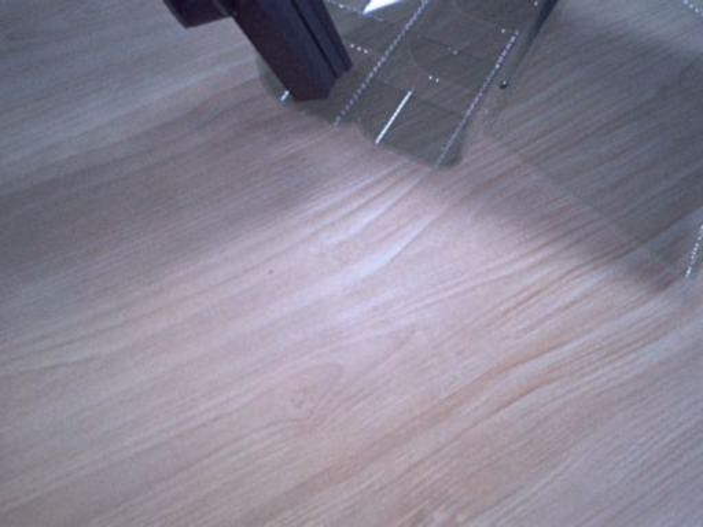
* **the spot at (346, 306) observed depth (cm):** 29
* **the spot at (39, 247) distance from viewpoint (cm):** 30
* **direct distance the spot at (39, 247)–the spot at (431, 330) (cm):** 20
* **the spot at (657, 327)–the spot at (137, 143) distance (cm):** 29
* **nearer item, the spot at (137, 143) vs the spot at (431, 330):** spot at (431, 330)
